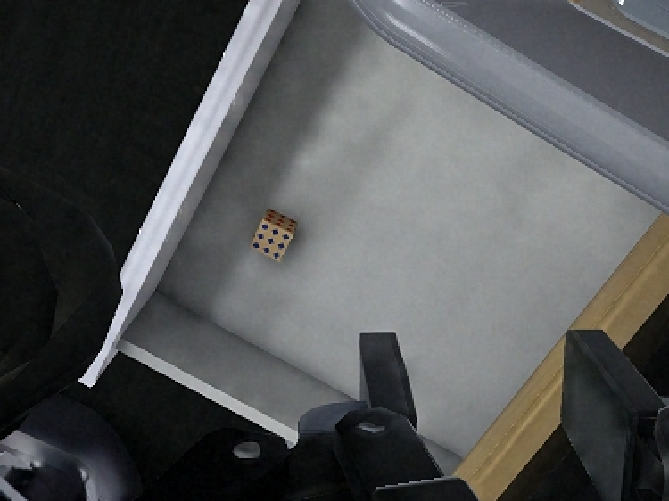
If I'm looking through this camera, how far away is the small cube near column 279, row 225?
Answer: 688 millimetres
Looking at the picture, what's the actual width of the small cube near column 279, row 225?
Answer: 28 millimetres
